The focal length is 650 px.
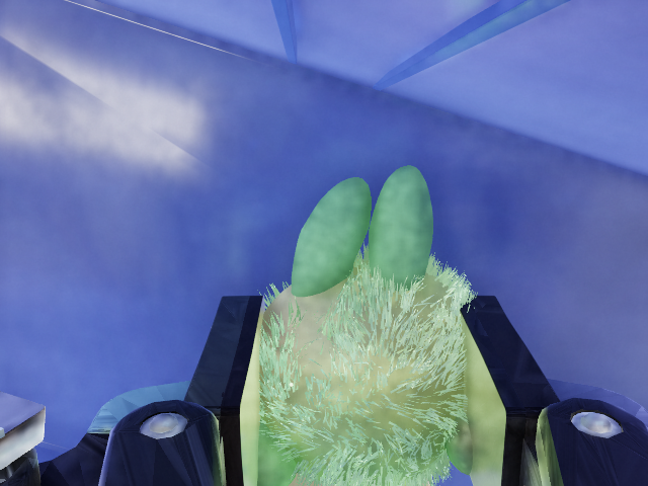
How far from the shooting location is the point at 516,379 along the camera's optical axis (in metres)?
0.086

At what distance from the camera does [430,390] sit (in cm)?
9.9

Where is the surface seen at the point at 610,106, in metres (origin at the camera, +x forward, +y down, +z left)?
(0.072, -0.015, -0.032)

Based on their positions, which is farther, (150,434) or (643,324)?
(643,324)

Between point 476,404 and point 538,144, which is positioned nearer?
point 476,404

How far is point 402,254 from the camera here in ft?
0.333

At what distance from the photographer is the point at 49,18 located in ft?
0.386

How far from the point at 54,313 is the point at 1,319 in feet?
0.037

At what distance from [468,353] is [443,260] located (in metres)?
0.033

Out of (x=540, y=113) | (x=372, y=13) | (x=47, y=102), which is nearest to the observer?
(x=372, y=13)

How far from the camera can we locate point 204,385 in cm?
8.4

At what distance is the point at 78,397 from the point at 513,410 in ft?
0.320

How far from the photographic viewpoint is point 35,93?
4.78 inches

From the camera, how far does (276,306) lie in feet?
0.357

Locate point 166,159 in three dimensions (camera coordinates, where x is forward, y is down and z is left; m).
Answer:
(0.125, -0.016, 0.030)

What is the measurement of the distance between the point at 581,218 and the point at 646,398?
43mm

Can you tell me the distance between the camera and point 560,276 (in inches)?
5.14
